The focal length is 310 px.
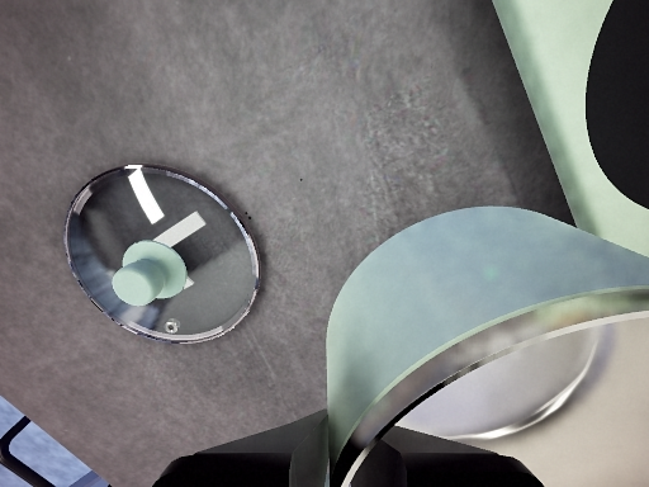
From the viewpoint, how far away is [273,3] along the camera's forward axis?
0.189 metres

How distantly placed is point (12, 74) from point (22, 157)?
0.188ft

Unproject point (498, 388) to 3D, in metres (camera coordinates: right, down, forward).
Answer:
(0.104, 0.086, 0.182)

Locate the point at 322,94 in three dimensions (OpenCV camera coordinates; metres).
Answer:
(-0.001, -0.100, 0.206)

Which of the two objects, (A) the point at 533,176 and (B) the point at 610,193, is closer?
(B) the point at 610,193

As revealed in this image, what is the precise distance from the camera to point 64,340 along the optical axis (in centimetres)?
29.5

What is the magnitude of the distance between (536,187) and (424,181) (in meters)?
0.081

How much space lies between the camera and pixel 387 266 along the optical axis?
5.21 inches

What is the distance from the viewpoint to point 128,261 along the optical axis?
233mm

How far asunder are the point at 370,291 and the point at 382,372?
0.042 m

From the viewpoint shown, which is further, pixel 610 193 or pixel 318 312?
pixel 318 312

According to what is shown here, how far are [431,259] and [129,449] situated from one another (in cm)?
41.9

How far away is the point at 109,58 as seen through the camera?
0.204m

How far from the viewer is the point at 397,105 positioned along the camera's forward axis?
207 millimetres

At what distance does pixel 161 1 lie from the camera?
19.1cm

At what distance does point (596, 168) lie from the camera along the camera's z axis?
0.163 metres

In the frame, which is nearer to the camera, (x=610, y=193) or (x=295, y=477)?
(x=295, y=477)
